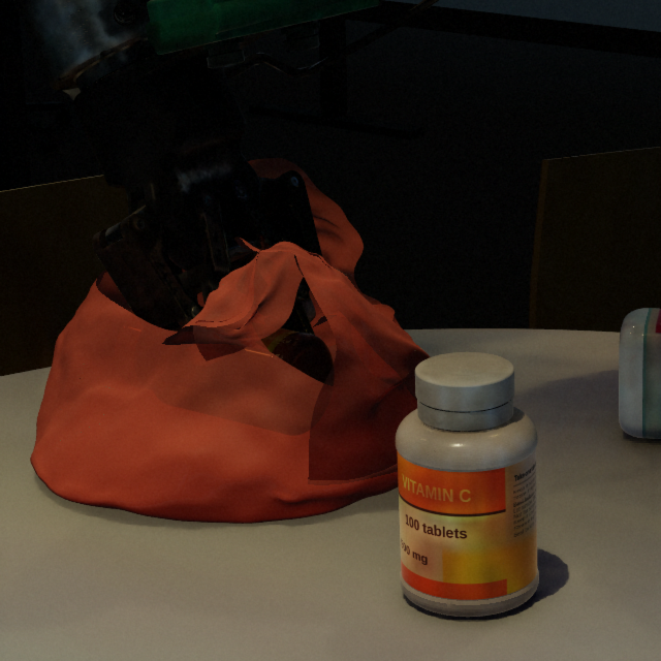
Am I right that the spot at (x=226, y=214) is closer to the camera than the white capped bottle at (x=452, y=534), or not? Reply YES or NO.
NO
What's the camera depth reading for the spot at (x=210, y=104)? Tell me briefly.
About 40.6 inches.
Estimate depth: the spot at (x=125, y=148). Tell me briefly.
The spot at (x=125, y=148) sits about 40.5 inches away.
